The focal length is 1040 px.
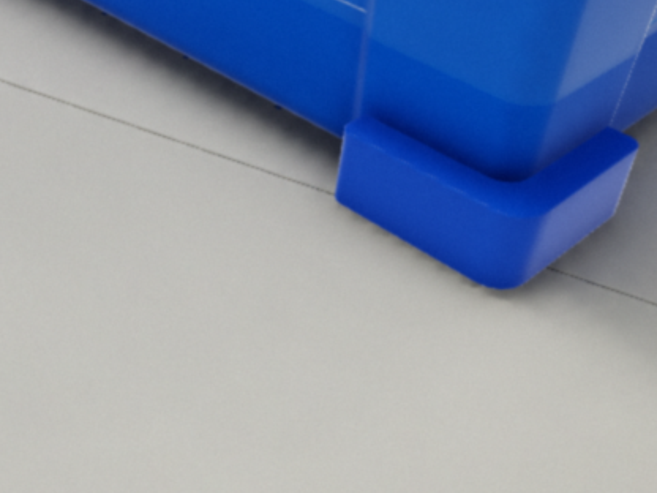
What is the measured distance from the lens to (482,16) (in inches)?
7.09

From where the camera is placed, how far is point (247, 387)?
0.552ft

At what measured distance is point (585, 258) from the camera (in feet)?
0.681

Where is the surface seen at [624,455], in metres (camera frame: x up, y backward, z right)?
(-0.033, -0.167, 0.046)

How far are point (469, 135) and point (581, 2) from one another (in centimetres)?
3.1

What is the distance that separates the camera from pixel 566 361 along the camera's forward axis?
18.3 centimetres

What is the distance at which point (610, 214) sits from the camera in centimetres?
21.7

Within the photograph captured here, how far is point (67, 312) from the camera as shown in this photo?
0.178m

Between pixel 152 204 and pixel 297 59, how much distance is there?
0.043 metres

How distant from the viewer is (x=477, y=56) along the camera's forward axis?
0.605 feet

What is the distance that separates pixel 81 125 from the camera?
226 millimetres

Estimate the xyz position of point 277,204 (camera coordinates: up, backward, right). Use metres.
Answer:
(0.008, -0.210, -0.011)

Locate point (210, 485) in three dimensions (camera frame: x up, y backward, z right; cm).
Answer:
(-3.5, -15.1, -1.7)

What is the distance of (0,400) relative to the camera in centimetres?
15.9
